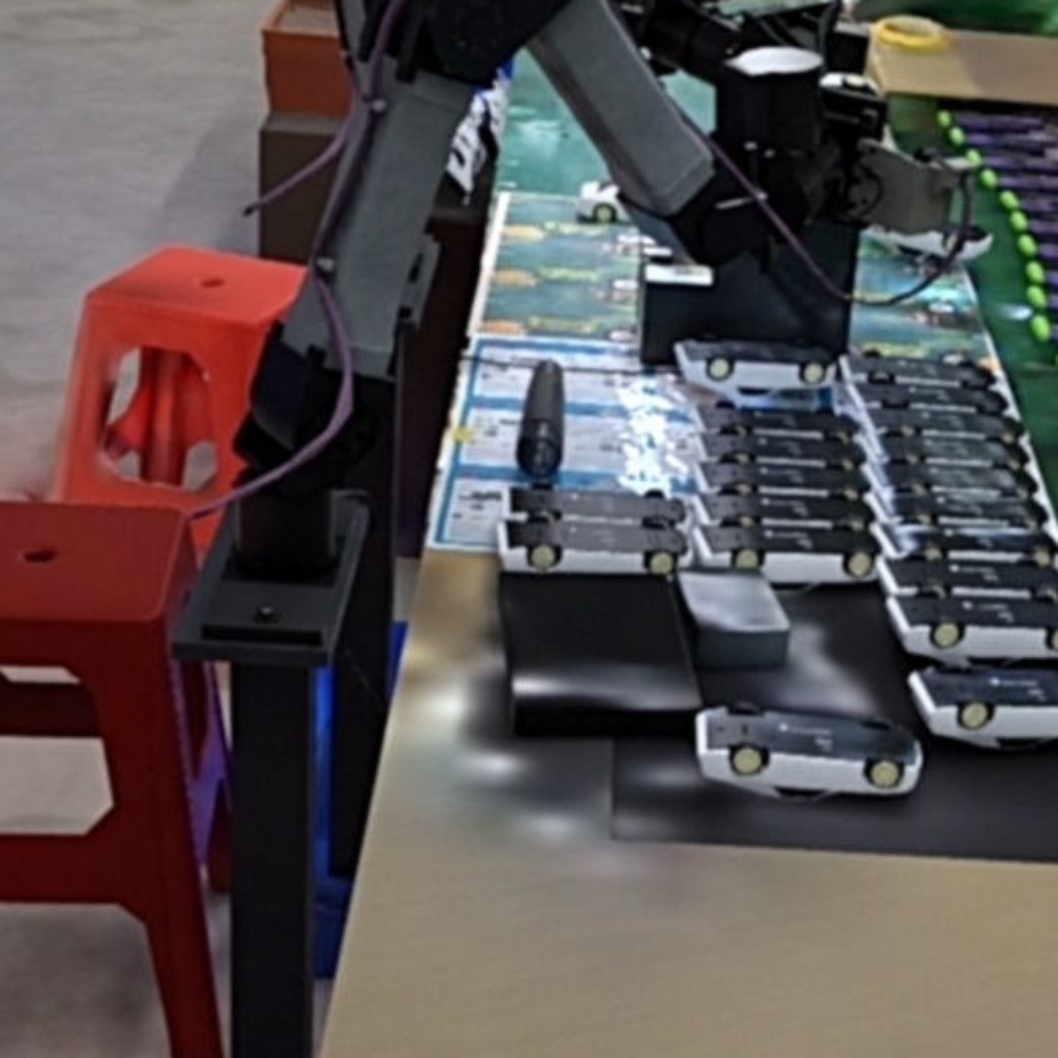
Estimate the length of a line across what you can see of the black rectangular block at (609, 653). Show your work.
Physical span ≈ 11.4 cm
Endpoints: (503, 653), (687, 653)
Span in pixels = 687 − 503 = 184 px
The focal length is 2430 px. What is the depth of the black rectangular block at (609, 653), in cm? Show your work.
Depth = focal length × physical span / span in pixels = 2430 × 11.4 / 184 = 150.6 cm
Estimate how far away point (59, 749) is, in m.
2.803
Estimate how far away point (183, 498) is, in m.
2.916
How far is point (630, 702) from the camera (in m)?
1.448
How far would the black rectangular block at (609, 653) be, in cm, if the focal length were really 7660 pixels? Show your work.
Depth = focal length × physical span / span in pixels = 7660 × 11.4 / 184 = 474.6 cm
